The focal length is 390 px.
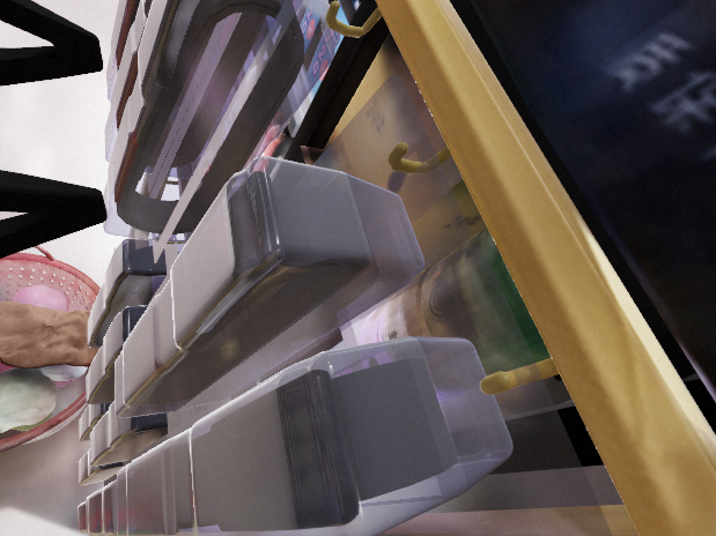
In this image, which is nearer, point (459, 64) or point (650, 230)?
point (650, 230)

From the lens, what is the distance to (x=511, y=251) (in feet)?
0.38

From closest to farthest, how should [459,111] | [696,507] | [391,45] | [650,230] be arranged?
[696,507]
[650,230]
[459,111]
[391,45]

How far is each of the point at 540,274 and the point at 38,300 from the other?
0.94 m

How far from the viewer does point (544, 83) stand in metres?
0.15

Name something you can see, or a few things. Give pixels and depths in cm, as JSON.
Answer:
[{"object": "yellow display rack", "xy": [598, 365], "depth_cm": 9.8}]

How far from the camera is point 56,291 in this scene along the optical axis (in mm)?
785

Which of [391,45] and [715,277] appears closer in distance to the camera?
[715,277]

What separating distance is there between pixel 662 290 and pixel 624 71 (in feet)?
0.27

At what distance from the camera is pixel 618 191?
0.12m

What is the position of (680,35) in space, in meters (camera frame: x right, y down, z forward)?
(0.103, -0.074, 0.124)

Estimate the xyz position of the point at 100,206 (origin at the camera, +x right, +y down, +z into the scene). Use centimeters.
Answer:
(-8.2, -2.0, 12.2)

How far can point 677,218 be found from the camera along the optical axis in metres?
0.10

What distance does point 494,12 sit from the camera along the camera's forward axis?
172mm

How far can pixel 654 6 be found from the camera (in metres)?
0.13

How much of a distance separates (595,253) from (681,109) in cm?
5.3

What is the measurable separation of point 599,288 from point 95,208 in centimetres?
14.9

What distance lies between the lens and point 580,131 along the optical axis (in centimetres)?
13.5
